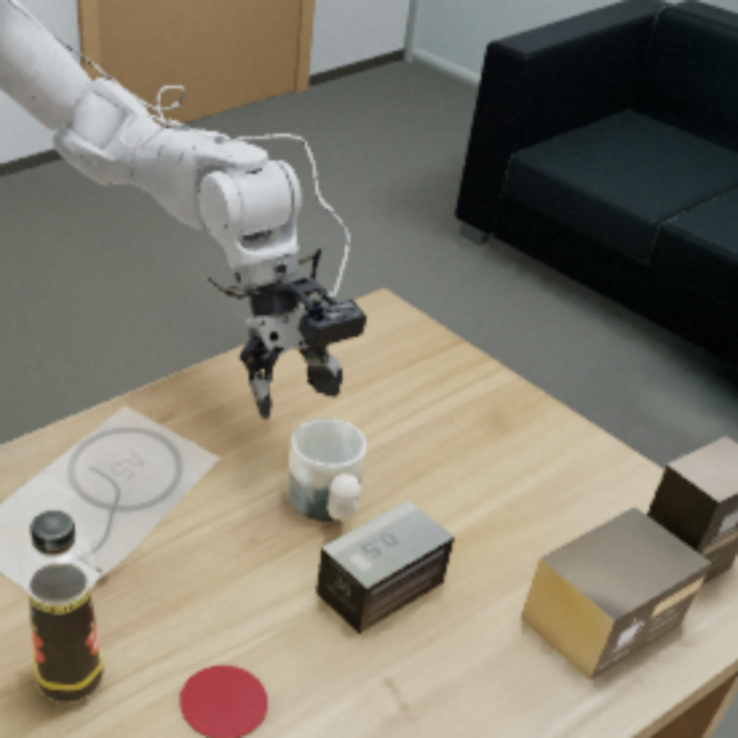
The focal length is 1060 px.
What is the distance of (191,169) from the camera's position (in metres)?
1.25

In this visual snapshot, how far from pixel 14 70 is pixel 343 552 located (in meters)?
0.71

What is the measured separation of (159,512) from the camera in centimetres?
126.8

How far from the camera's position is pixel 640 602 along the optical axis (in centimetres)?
111.1

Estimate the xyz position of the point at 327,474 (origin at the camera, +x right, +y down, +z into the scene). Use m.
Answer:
(-0.049, 0.125, 1.239)

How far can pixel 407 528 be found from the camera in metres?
1.19

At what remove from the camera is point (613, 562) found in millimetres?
1154

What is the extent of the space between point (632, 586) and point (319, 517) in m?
0.36

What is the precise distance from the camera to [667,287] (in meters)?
2.98

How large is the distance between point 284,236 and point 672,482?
1.683 ft

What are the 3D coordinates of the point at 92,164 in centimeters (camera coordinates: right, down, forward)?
(-36.3, -26.8, 137.9)

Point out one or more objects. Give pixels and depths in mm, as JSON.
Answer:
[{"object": "black box", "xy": [383, 560], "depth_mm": 1147}, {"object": "brown printed box", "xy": [632, 608], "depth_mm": 1104}]

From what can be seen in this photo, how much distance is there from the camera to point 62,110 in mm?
1349

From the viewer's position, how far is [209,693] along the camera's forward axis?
3.475 ft
